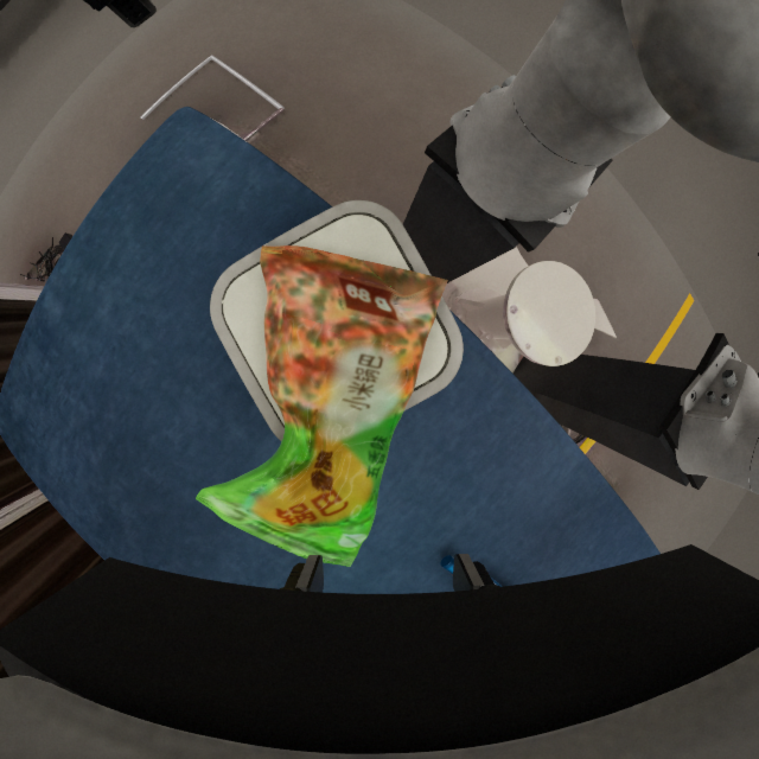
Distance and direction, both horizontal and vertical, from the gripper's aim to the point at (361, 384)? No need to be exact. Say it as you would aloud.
Left by one inch / up by four inches.
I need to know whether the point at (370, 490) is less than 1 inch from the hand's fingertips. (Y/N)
N.
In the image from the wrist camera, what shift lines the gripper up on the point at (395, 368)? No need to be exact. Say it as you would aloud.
Right by zero inches / up by four inches.
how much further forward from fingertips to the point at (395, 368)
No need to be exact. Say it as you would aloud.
One inch.
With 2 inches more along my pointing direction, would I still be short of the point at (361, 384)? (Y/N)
N.
